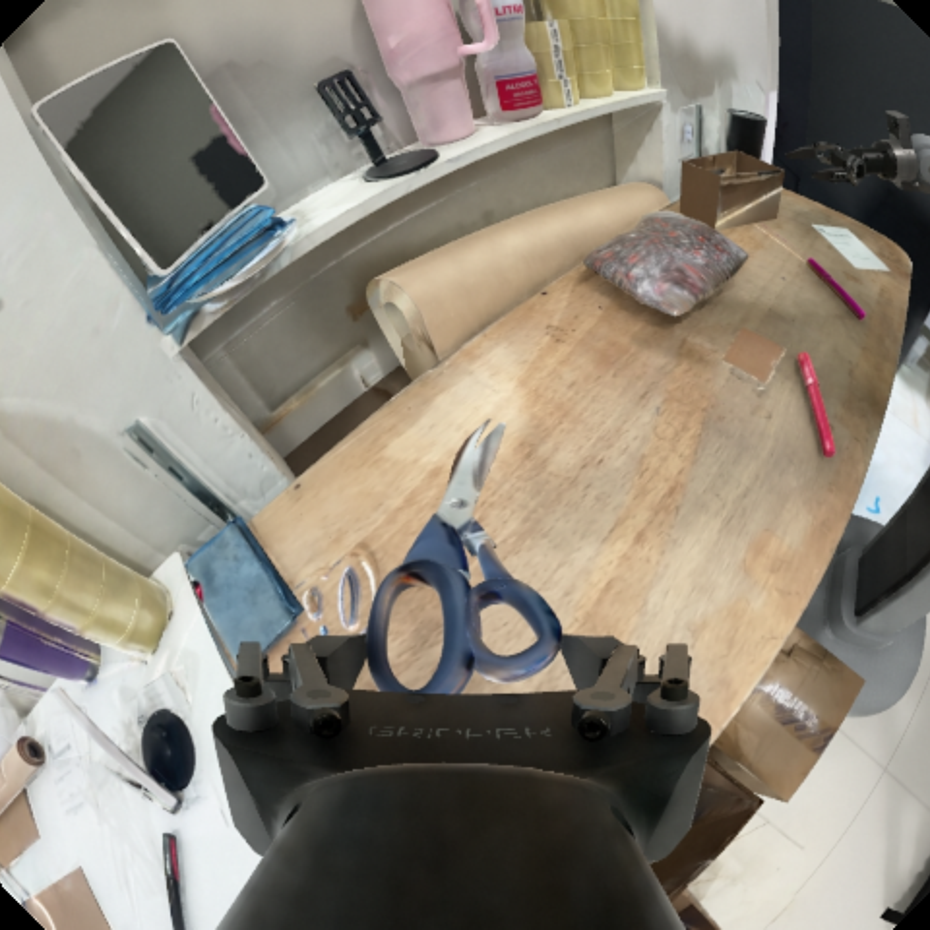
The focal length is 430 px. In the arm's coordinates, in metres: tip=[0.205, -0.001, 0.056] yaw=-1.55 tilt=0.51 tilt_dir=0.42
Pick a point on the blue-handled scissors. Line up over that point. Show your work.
Blue-handled scissors: at (427, 566)
Where the gripper would land: (509, 672)
Offset right in the image ≈ -0.017 m
Offset up in the image ≈ 0.032 m
Image right, in the arm's axes = (cos(yaw), sin(yaw)) = (cos(-1.55), sin(-1.55)) = (0.021, -1.000)
Image up, in the arm's axes = (-sin(yaw), cos(yaw)) = (1.000, 0.021)
Move = offset right × image right + offset up × image up = -0.017 × (0.021, -1.000) + 0.032 × (1.000, 0.021) = (0.032, 0.018) m
Target = tip + move = (0.205, -0.001) + (0.032, 0.018) = (0.237, 0.017) m
Length of the move = √(0.032² + 0.018²) = 0.037 m
Already lined up (within 0.02 m)? 0.037 ≥ 0.02, so no
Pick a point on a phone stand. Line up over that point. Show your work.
Phone stand: at (159, 739)
Where the gripper would land: (509, 672)
Offset right in the image ≈ -0.348 m
Offset up in the image ≈ -0.101 m
Image right, in the arm's axes = (cos(yaw), sin(yaw)) = (cos(-1.55), sin(-1.55)) = (0.021, -1.000)
Image up, in the arm's axes = (-sin(yaw), cos(yaw)) = (1.000, 0.021)
Move = offset right × image right + offset up × image up = -0.348 × (0.021, -1.000) + (-0.101) × (1.000, 0.021) = (-0.108, 0.346) m
Target = tip + move = (0.205, -0.001) + (-0.108, 0.346) = (0.097, 0.345) m
Length of the move = √((-0.108)² + 0.346²) = 0.362 m
Already lined up (within 0.02 m)? 0.362 ≥ 0.02, so no
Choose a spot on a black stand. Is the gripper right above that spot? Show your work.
Black stand: at (396, 169)
Where the gripper would land: (509, 672)
Offset right in the image ≈ -0.064 m
Offset up in the image ≈ 0.435 m
Image right, in the arm's axes = (cos(yaw), sin(yaw)) = (cos(-1.55), sin(-1.55)) = (0.021, -1.000)
Image up, in the arm's axes = (-sin(yaw), cos(yaw)) = (1.000, 0.021)
Move = offset right × image right + offset up × image up = -0.064 × (0.021, -1.000) + 0.435 × (1.000, 0.021) = (0.434, 0.073) m
Target = tip + move = (0.205, -0.001) + (0.434, 0.073) = (0.639, 0.072) m
Length of the move = √(0.434² + 0.073²) = 0.440 m
Lined up (within 0.02 m)? 0.440 ≥ 0.02, so no
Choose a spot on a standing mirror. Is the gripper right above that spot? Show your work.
Standing mirror: at (157, 138)
Where the gripper would land: (509, 672)
Offset right in the image ≈ -0.227 m
Offset up in the image ≈ 0.325 m
Image right, in the arm's axes = (cos(yaw), sin(yaw)) = (cos(-1.55), sin(-1.55)) = (0.021, -1.000)
Image up, in the arm's axes = (-sin(yaw), cos(yaw)) = (1.000, 0.021)
Move = offset right × image right + offset up × image up = -0.227 × (0.021, -1.000) + 0.325 × (1.000, 0.021) = (0.320, 0.234) m
Target = tip + move = (0.205, -0.001) + (0.320, 0.234) = (0.525, 0.233) m
Length of the move = √(0.320² + 0.234²) = 0.396 m
Lined up (within 0.02 m)? 0.396 ≥ 0.02, so no
